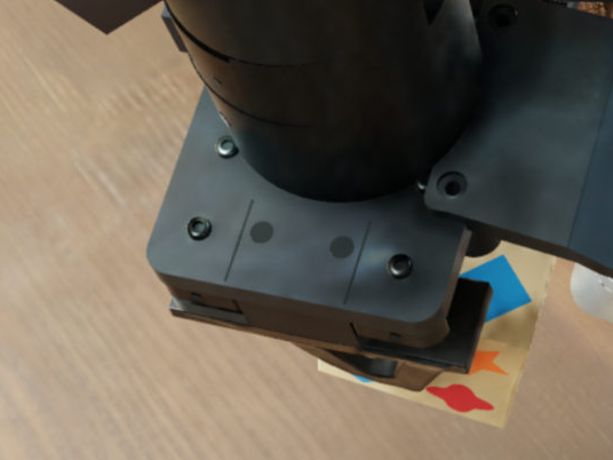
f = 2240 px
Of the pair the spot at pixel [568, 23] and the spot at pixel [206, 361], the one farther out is the spot at pixel [206, 361].
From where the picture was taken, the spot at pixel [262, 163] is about 46 cm away.
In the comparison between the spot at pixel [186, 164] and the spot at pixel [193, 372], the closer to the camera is the spot at pixel [186, 164].
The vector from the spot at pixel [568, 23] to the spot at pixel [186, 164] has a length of 8 cm.
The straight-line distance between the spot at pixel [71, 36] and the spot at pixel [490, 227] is 37 cm.
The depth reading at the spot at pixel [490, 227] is 45 cm.
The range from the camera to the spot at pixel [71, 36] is 80 cm.
